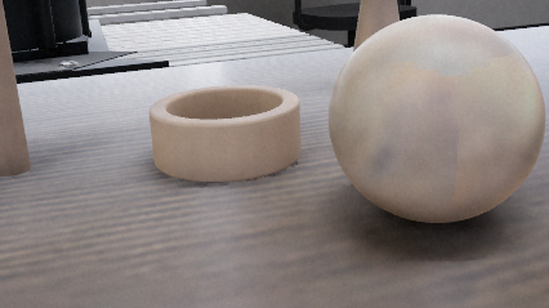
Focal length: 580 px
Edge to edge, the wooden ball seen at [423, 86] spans 1.5in.
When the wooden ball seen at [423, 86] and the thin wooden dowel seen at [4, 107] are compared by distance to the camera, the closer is the wooden ball.
